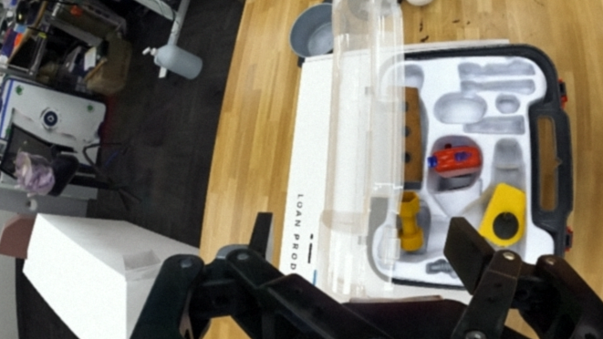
**What's the spacing between the jaw tips and the yellow toy tape measure near column 500, row 215?
a: 412 millimetres b: 81 millimetres c: 139 millimetres d: 239 millimetres**
d

**What's the spacing between the jaw tips and the spot at column 512, row 141?
a: 788 millimetres b: 1367 millimetres c: 455 millimetres d: 262 millimetres**
d

**What's the spacing between the jaw tips and the spot at column 541, row 115?
a: 286 millimetres b: 487 millimetres**
a

